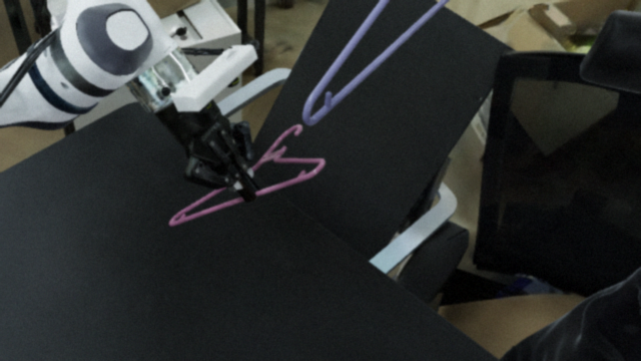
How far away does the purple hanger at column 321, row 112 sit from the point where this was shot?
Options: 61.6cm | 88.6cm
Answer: 61.6cm
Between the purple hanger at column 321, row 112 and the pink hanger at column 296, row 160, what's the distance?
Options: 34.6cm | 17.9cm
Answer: 34.6cm
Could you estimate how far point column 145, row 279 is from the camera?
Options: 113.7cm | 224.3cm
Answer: 113.7cm
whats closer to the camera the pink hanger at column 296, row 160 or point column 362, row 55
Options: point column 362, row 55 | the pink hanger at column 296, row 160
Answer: the pink hanger at column 296, row 160
